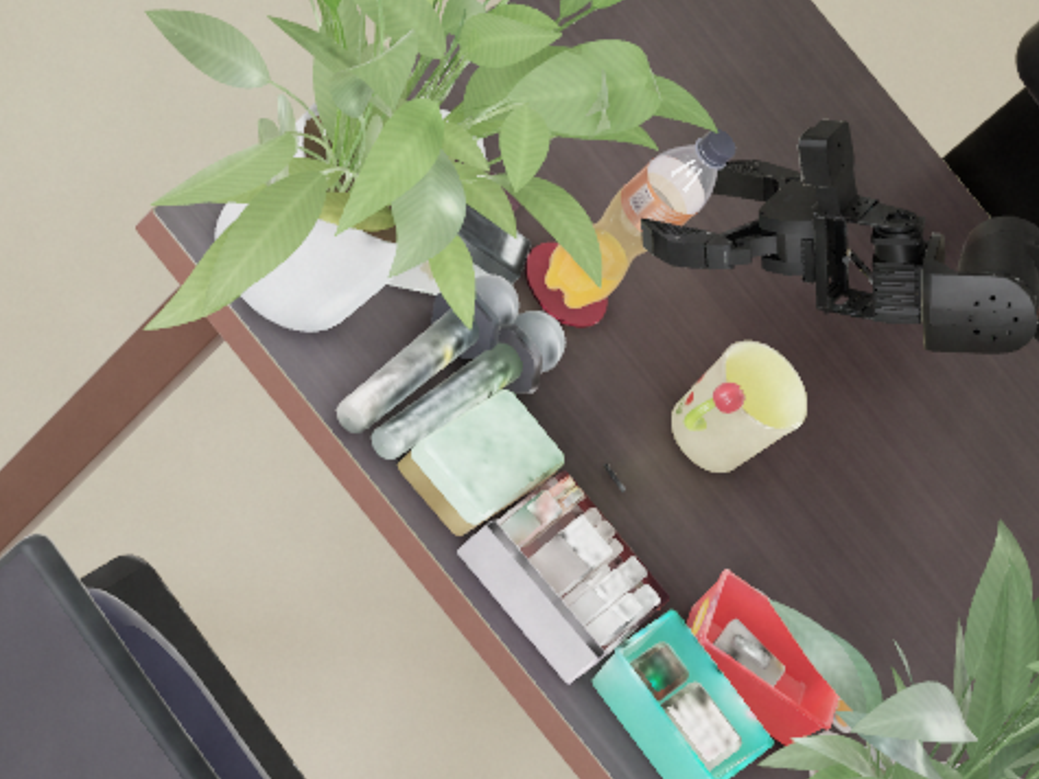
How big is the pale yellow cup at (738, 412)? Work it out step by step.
Real size ≈ 12.7 cm
Edge pixels: (691, 460), (789, 362)
Size in pixels = √((789 − 691)² + (460 − 362)²) = 139 px
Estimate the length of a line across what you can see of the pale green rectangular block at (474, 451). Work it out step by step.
Real size ≈ 8.9 cm
Edge pixels: (453, 420), (509, 504)
Size in pixels = √((509 − 453)² + (504 − 420)²) = 101 px
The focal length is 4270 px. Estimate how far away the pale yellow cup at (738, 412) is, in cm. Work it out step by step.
Depth = focal length × real size ÷ size in pixels = 4270 × 12.7 ÷ 139 = 390.1 cm
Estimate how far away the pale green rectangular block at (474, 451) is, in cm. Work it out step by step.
Depth = focal length × real size ÷ size in pixels = 4270 × 8.9 ÷ 101 = 376.3 cm
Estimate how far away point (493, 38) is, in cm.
340.8
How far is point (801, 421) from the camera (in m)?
3.867
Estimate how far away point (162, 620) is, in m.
3.770
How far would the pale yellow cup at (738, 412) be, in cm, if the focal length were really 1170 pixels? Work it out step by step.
Depth = focal length × real size ÷ size in pixels = 1170 × 12.7 ÷ 139 = 106.9 cm
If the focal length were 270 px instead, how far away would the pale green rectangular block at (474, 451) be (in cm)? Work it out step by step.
Depth = focal length × real size ÷ size in pixels = 270 × 8.9 ÷ 101 = 23.8 cm
